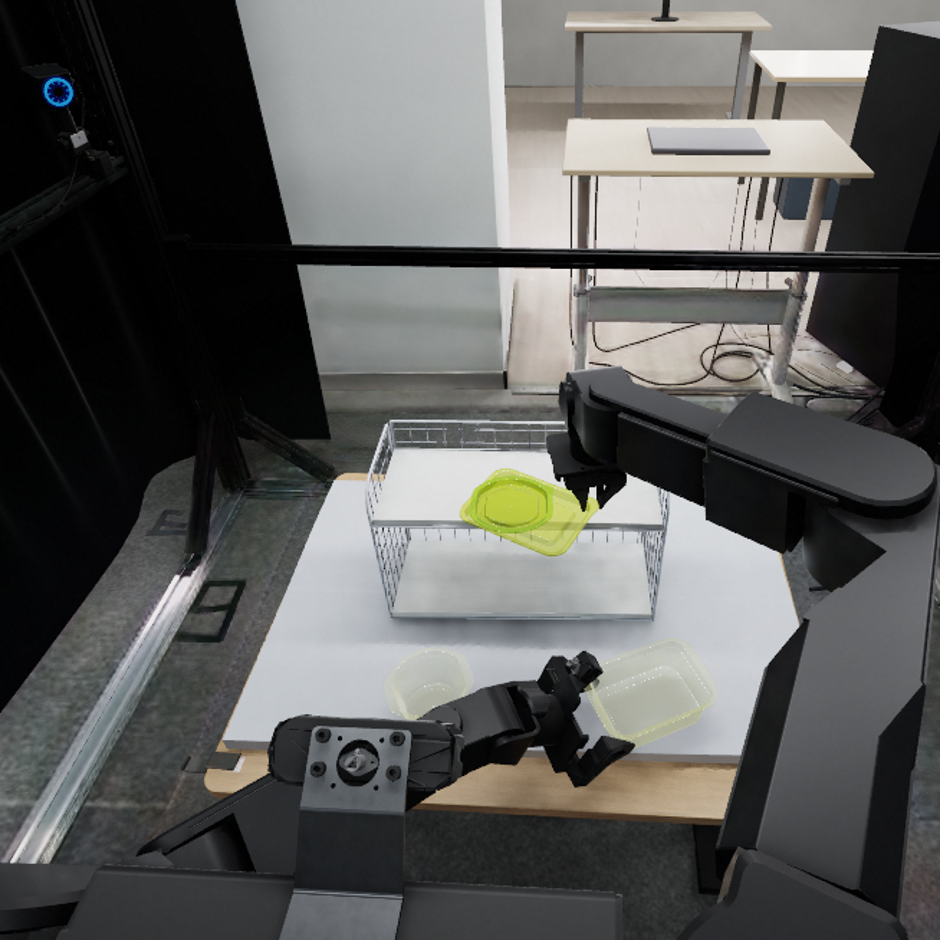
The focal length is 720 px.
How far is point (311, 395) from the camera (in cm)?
209.6
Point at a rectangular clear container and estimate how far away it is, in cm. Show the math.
Position in the image: (671, 696)
Endpoints: (596, 715), (706, 667)
Size in pixels = sqrt((706 - 596)^2 + (715 - 667)^2) = 120 px
Physical size: about 16.1 cm
Depth = focal length * physical size / size in pixels = 720 * 16.1 / 120 = 96.6 cm
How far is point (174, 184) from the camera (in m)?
1.763
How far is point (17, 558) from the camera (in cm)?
143.2
